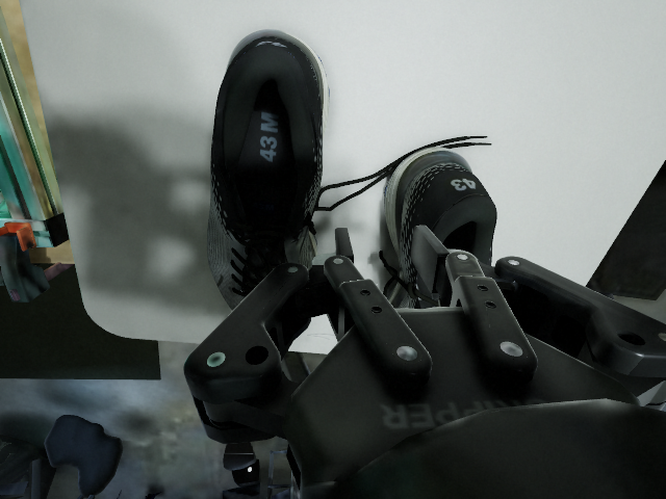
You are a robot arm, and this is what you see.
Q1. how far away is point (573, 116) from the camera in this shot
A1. It's about 28.8 centimetres away.

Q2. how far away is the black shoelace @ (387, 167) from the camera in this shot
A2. It's about 29.2 centimetres away.

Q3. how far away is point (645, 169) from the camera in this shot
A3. It's about 31.7 centimetres away.

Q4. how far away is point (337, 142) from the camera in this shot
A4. It's about 28.3 centimetres away.

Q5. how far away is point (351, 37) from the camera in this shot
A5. It's about 24.7 centimetres away.

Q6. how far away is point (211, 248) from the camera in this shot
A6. It's about 26.7 centimetres away.

